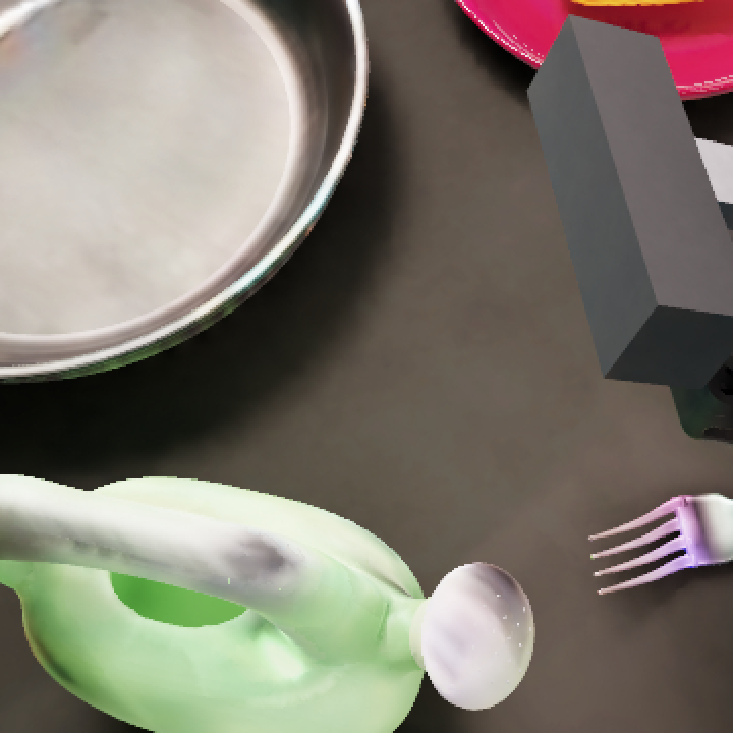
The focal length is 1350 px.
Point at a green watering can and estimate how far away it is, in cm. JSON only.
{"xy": [159, 560], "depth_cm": 32.8}
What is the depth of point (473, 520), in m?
0.460
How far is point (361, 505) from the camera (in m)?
0.461
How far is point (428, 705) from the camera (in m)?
0.434
